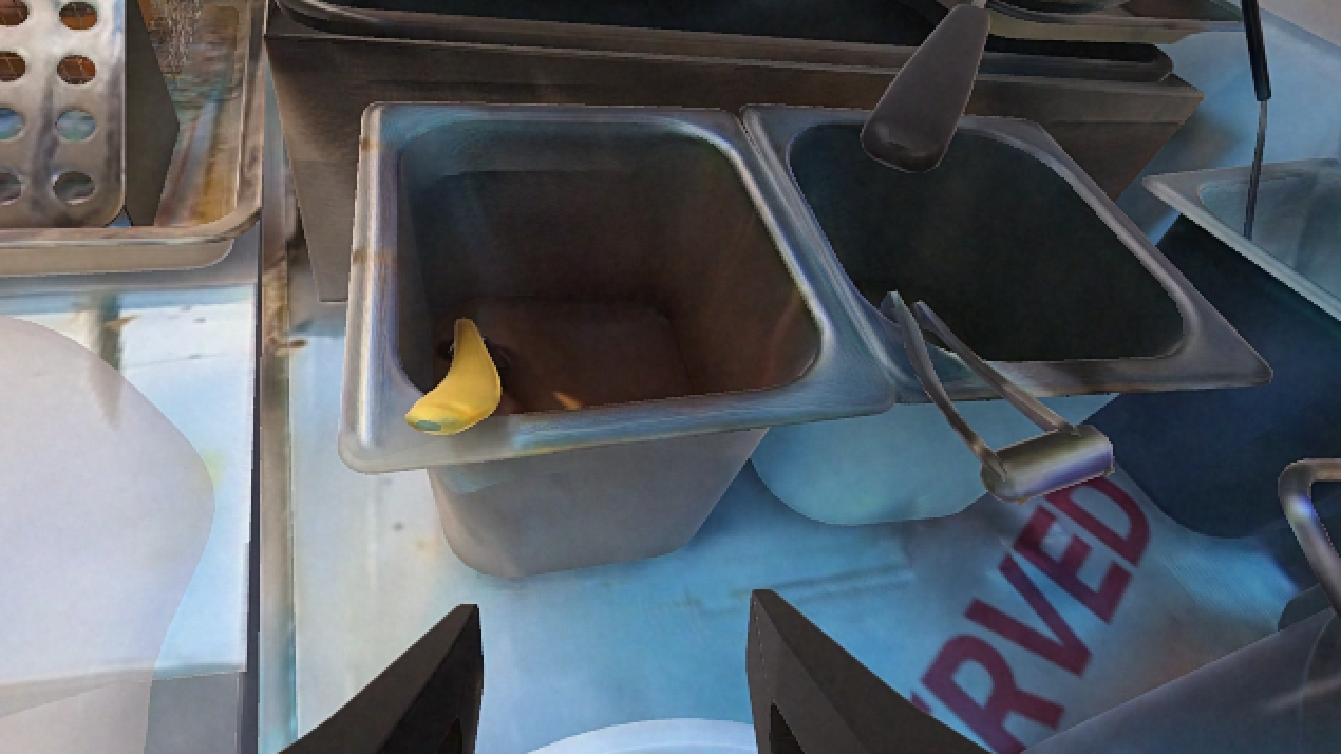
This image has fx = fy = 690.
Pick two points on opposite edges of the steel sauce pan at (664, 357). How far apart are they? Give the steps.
Real size ≈ 16.1 cm
Opposite edges: (346, 337), (873, 348)
Size in pixels = √((873 - 346)² + (348 - 337)²) = 527 px
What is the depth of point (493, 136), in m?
0.291
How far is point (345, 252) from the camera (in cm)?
36.5
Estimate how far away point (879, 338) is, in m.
0.230
